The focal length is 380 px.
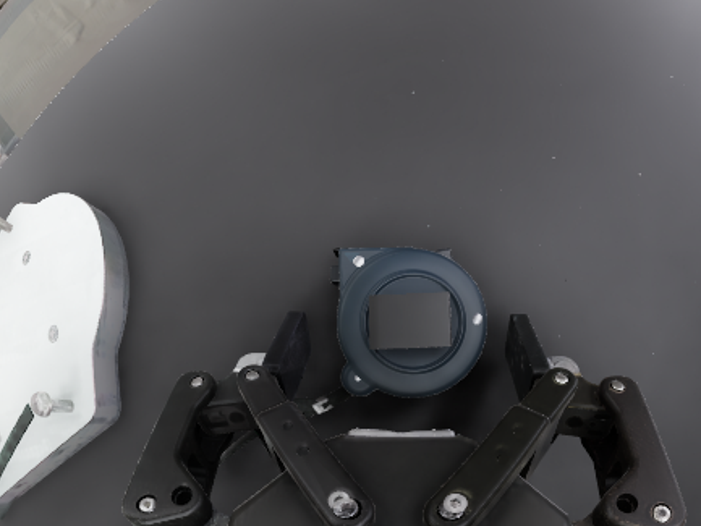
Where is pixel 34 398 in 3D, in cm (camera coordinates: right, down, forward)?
(-16.4, 6.9, 14.2)

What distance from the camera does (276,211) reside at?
0.674 ft

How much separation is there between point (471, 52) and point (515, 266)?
0.154 m

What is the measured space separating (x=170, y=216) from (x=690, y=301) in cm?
30.8

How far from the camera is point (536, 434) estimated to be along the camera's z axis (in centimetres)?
8.3

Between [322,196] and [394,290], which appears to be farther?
[322,196]

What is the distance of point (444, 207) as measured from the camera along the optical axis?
7.51 inches

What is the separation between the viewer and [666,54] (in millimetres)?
204

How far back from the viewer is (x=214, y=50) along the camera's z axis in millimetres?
263

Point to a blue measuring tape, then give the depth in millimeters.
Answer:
(433,314), 139 millimeters

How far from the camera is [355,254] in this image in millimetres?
155

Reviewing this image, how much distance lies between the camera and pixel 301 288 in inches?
7.46

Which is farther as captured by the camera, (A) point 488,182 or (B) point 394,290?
(A) point 488,182

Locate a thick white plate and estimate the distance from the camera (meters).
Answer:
(63,334), 0.180 meters

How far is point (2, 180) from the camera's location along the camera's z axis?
0.901 feet

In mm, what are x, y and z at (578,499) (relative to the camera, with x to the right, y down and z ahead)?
(103, 116, 135)

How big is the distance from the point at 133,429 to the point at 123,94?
257mm

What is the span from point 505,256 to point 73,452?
11.05 inches

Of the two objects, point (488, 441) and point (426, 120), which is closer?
point (488, 441)
